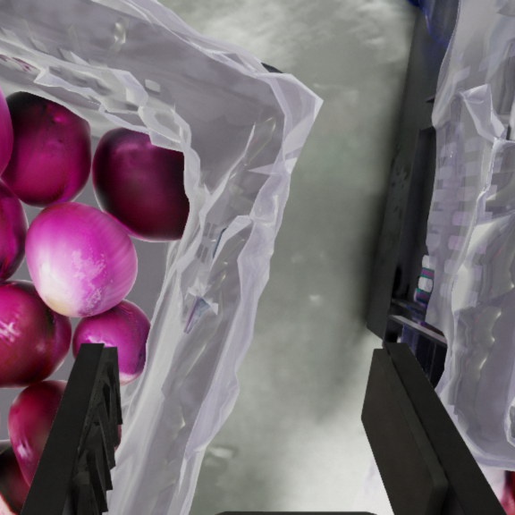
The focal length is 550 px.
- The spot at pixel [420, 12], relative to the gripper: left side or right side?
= right
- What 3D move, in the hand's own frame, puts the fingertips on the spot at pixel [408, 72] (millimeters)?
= right by 159; up by 24; forward by 350
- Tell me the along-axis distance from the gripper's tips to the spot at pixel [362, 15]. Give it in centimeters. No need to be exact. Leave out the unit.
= 37
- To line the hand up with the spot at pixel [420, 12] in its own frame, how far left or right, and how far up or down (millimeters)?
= right by 165; up by 68
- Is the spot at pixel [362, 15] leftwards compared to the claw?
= no
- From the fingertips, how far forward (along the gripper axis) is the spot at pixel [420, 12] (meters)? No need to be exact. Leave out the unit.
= 0.36
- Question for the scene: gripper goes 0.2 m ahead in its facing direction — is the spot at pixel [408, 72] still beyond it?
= yes
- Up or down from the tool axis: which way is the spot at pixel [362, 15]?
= up
